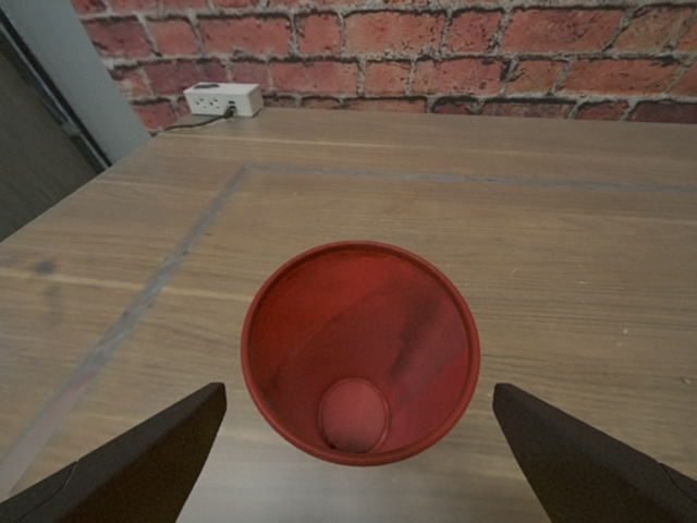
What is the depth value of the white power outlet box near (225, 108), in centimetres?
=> It's about 54.8 cm away.
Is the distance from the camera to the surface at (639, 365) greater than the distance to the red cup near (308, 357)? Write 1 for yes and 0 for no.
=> 1
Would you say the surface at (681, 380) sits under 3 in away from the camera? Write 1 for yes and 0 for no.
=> 0
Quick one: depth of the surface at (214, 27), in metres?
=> The surface at (214, 27) sits about 0.515 m away.
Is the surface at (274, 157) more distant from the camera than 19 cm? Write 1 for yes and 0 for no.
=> 1
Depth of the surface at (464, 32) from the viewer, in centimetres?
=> Roughly 48.0 cm from the viewpoint.
